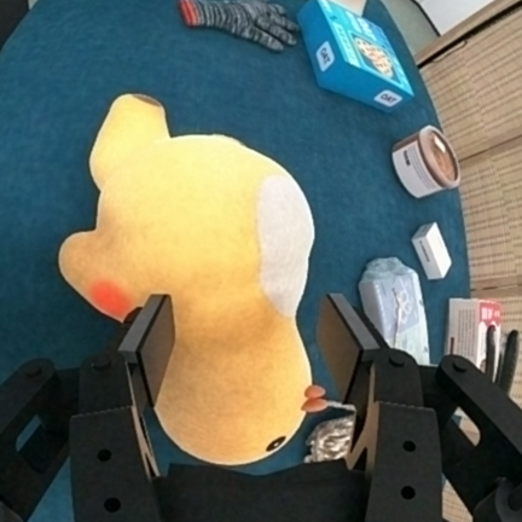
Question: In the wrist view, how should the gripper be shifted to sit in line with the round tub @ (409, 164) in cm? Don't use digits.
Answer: right: twenty-one centimetres / up: seven centimetres

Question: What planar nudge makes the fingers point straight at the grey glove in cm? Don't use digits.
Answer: left: zero centimetres / up: twenty-four centimetres

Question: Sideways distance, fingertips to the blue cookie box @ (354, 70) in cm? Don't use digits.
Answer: right: thirteen centimetres

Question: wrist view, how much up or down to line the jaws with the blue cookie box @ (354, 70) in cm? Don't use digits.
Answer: up: eighteen centimetres

